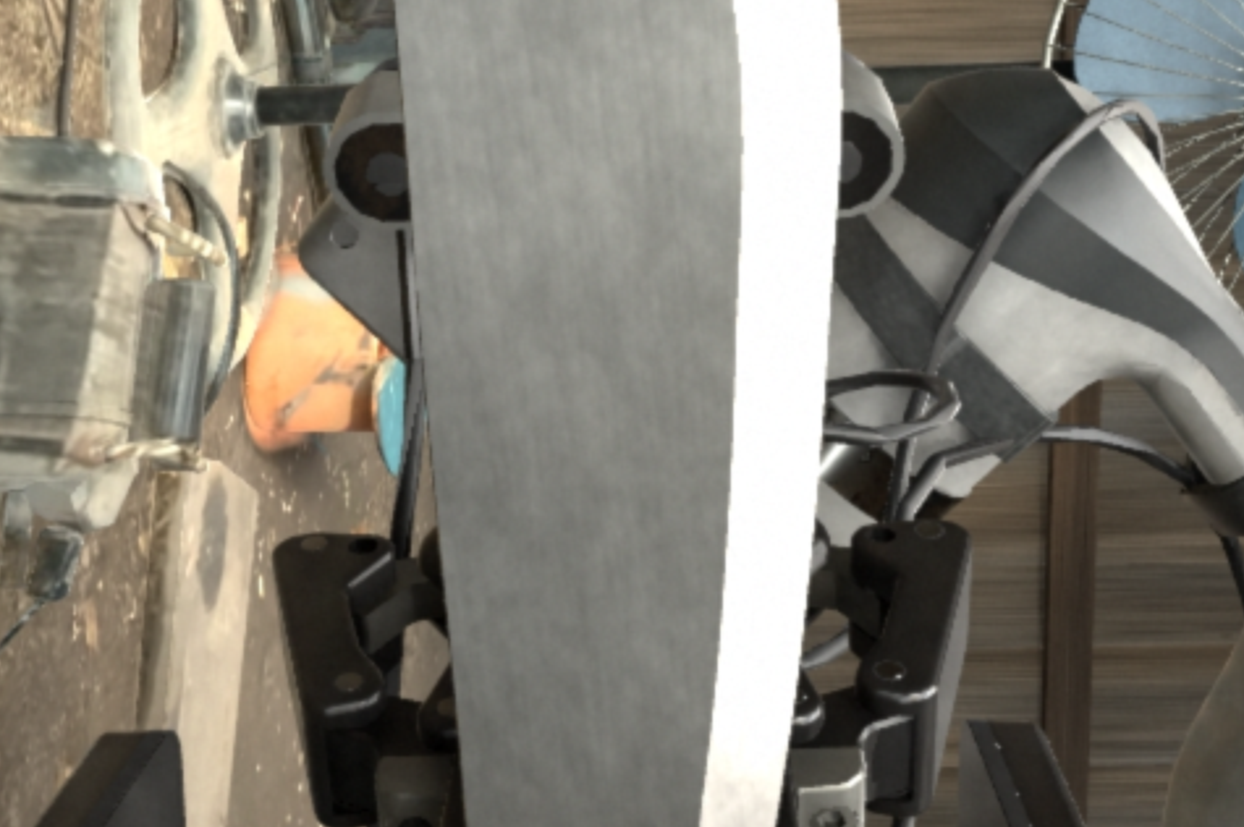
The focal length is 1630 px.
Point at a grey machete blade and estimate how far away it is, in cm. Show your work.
Pixel: (603, 632)
Edges: (413, 266), (835, 222)
Span in the image = sqrt((835 - 413)^2 + (266 - 222)^2) = 424 px
Physical span ≈ 5.7 cm
Depth = focal length * physical span / span in the image = 1630 * 5.7 / 424 = 21.9 cm
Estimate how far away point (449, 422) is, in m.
0.226
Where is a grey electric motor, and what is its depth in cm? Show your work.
Pixel: (58, 349)
Edges: (29, 596), (103, 139)
Span in the image = sqrt((103 - 29)^2 + (596 - 139)^2) = 463 px
Physical span ≈ 23.2 cm
Depth = focal length * physical span / span in the image = 1630 * 23.2 / 463 = 81.7 cm
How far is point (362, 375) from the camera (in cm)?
150.1
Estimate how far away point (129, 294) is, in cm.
82.5
